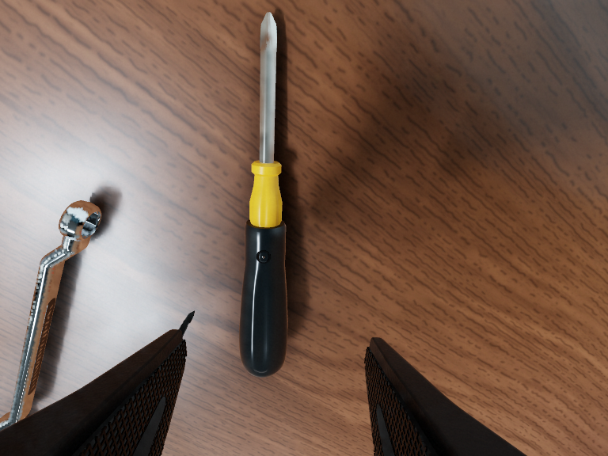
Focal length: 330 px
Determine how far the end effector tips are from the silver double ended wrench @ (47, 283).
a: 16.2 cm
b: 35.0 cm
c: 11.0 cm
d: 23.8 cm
c
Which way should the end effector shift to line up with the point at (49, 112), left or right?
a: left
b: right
a
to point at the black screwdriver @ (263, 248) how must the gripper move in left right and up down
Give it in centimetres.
Left: 0.8 cm, then up: 1.1 cm.
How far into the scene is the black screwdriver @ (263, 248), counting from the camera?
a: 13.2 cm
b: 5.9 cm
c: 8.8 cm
a
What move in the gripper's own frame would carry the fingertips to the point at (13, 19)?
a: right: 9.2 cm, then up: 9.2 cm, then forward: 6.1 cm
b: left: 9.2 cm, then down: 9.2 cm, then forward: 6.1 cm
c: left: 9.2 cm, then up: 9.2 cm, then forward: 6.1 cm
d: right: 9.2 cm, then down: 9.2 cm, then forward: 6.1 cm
c
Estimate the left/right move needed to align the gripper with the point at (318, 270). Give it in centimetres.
Right: 1.6 cm.
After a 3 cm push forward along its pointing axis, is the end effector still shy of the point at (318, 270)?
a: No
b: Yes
b
